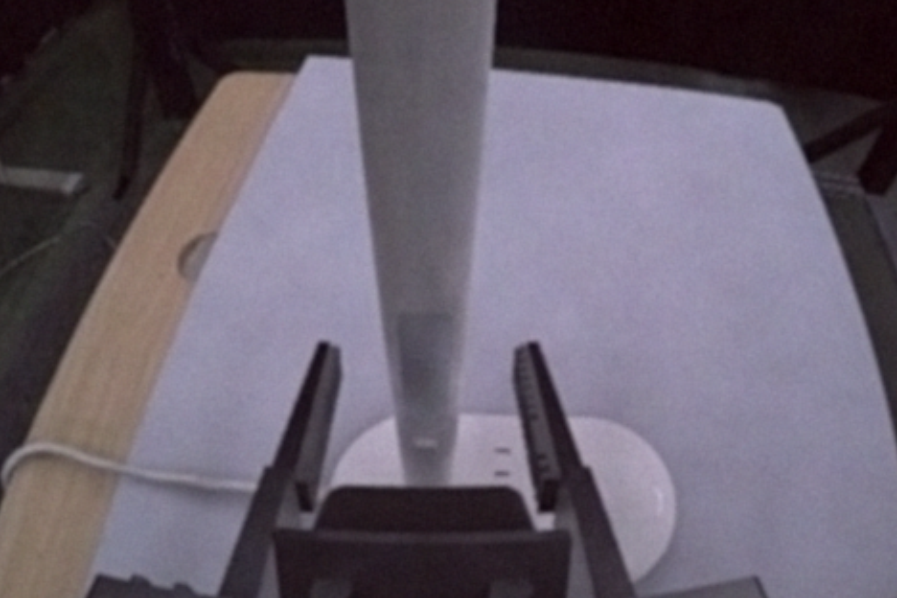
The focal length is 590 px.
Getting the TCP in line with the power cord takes 11.5 cm left and 13.7 cm down.
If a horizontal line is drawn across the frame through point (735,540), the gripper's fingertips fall above it.
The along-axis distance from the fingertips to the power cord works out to 7.1 cm.
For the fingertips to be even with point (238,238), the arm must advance 24.6 cm.
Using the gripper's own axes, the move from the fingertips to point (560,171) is 10.6 cm right, 3.3 cm down and 31.0 cm forward.
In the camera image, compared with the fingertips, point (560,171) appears higher.
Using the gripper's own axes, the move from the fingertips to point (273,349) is 10.0 cm left, 10.7 cm down and 16.4 cm forward.
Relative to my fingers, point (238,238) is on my left.
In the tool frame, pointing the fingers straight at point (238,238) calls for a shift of 14.2 cm left and 6.5 cm down.
